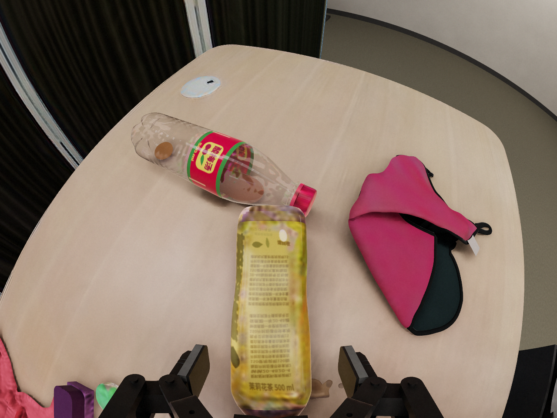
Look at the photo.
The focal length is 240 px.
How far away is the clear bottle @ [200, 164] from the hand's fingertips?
17.9cm
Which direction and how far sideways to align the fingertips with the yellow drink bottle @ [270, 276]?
0.2cm left
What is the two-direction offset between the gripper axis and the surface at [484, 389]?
23.7cm right; 10.7cm down
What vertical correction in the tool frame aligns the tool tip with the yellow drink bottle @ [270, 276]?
4.8cm up
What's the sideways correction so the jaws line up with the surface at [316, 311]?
3.9cm right
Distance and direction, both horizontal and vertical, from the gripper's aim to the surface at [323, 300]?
4.6cm right; 1.1cm up
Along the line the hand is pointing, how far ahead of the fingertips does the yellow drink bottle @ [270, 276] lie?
3.1cm
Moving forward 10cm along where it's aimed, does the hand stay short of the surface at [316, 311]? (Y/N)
N
